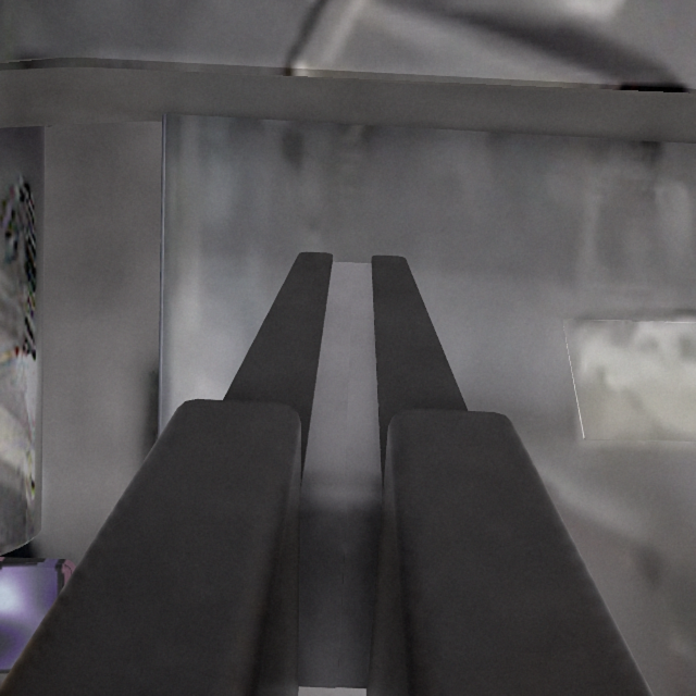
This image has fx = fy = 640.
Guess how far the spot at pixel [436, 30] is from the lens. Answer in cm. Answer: 12.3
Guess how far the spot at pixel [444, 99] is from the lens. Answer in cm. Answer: 13.5
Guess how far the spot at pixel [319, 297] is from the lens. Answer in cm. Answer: 6.8
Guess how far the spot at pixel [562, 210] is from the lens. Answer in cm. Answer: 16.5
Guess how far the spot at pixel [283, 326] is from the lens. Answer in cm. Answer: 6.0
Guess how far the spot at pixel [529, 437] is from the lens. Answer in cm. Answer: 17.2
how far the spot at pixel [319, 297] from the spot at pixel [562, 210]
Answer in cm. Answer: 11.7
